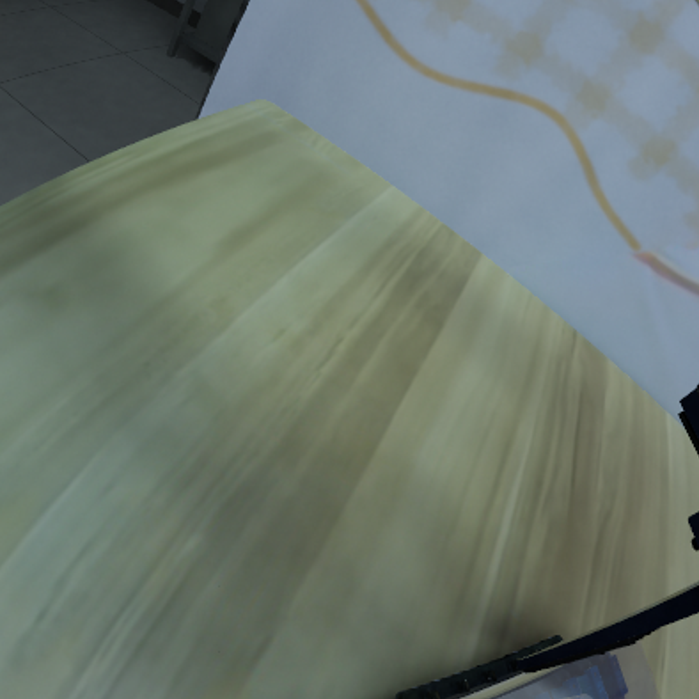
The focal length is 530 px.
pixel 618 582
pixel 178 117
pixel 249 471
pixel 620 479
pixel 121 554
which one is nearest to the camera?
pixel 121 554

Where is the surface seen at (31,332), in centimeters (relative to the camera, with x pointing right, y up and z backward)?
(-13.4, 0.8, -19.4)

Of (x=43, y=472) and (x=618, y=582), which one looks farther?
(x=618, y=582)

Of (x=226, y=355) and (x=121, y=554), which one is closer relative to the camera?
(x=121, y=554)

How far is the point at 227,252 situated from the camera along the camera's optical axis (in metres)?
0.28

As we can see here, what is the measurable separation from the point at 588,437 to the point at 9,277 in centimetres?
34.9

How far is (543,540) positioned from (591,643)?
4.67 inches

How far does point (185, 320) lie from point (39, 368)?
0.236 ft

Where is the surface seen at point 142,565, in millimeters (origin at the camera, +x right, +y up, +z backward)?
(-73, -73, -163)

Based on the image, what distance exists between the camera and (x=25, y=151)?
1.25 metres

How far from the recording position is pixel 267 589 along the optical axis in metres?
0.18

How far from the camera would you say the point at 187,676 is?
0.14 metres

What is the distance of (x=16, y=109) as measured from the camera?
133.8cm

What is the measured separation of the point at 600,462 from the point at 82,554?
30.4 cm

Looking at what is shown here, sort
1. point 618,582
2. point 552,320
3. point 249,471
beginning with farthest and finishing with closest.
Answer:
point 552,320 → point 618,582 → point 249,471

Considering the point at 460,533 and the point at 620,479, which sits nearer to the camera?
the point at 460,533

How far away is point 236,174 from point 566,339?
274 millimetres

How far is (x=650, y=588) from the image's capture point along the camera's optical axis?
0.866 feet

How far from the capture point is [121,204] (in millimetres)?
260

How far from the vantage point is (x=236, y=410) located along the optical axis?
220mm

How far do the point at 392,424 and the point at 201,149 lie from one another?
218 mm

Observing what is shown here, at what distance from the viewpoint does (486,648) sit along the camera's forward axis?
0.20 m

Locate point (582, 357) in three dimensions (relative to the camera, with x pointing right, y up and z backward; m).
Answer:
(0.183, -0.005, -0.387)
